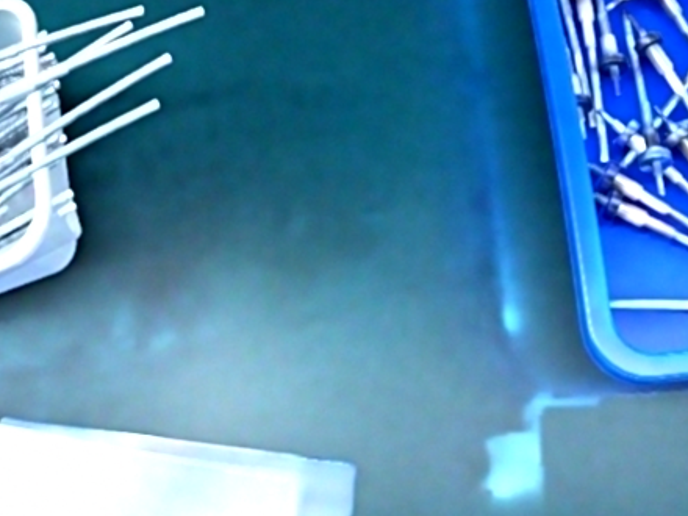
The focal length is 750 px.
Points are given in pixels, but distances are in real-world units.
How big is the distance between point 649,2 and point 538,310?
0.550 ft

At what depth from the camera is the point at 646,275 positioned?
0.983ft

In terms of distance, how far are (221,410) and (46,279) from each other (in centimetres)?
10.4

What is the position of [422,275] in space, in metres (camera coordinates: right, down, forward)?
(0.033, 0.007, 0.311)

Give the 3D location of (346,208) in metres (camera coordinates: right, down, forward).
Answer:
(0.001, -0.021, 0.322)

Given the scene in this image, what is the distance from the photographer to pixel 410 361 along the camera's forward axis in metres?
0.302

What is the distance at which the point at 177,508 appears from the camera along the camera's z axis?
0.288 m

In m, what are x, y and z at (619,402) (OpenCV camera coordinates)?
(0.113, 0.058, 0.289)

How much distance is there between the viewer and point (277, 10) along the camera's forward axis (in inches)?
13.88

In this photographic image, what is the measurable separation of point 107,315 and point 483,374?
16.4 centimetres

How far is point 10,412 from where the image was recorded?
1.027 ft

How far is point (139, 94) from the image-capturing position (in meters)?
0.347

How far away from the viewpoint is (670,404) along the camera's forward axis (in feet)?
0.940

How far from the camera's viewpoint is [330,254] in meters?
0.317

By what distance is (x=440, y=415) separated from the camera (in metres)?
0.295
